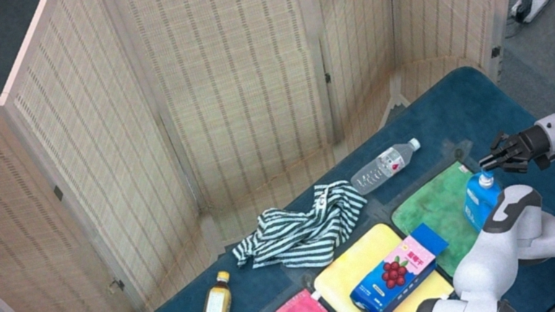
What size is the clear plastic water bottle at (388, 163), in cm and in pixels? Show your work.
Real size ~ 21.2 cm
Endpoints: (354, 188), (413, 145)
Apparent size = sqrt((413 - 354)**2 + (188 - 145)**2) = 73 px
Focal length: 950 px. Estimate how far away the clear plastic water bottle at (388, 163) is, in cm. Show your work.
Depth = focal length * real size / apparent size = 950 * 21.2 / 73 = 275.9 cm
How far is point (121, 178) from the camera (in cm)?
251.5
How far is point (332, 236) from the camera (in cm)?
267.0
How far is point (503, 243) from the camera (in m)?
2.006
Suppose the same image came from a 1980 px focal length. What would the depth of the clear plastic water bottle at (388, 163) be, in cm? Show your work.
Depth = focal length * real size / apparent size = 1980 * 21.2 / 73 = 575.0 cm
